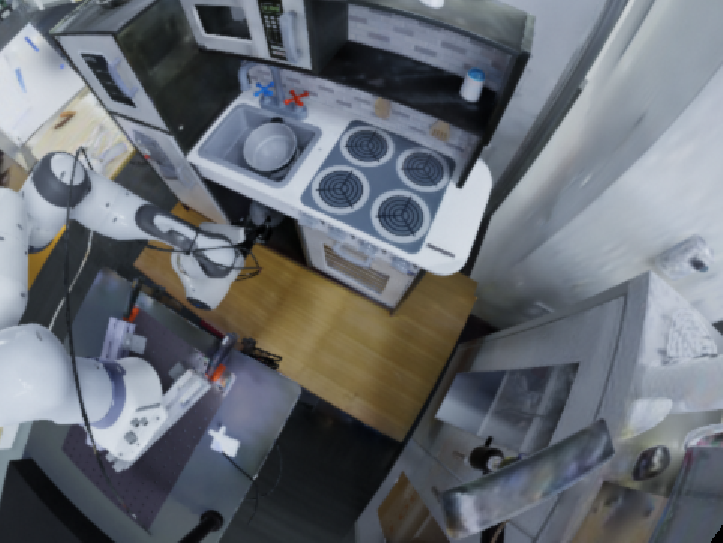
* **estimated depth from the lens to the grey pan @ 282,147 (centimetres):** 75
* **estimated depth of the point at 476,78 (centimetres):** 45
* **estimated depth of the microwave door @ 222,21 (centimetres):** 45
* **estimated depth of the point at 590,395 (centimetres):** 45
